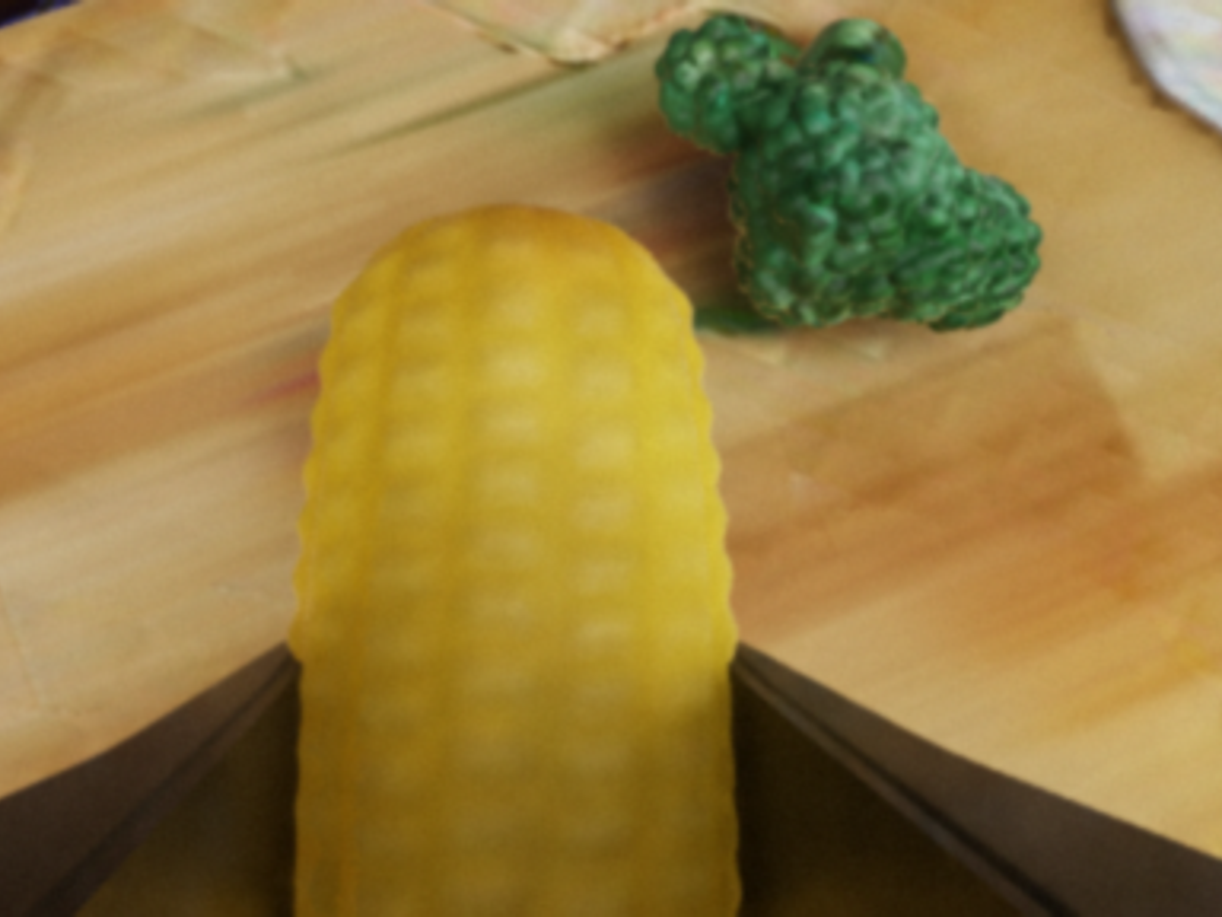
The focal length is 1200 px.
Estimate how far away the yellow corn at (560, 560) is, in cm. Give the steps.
Physical span ≈ 3.3 cm
Edges: (296, 564), (728, 558)
Apparent span = √((728 − 296)² + (564 − 558)²) = 432 px
Distance from the camera = focal length × physical span / apparent span = 1200 × 3.3 / 432 = 9.2 cm
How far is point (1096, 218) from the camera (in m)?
0.200
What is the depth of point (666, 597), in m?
0.087
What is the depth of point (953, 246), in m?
0.163
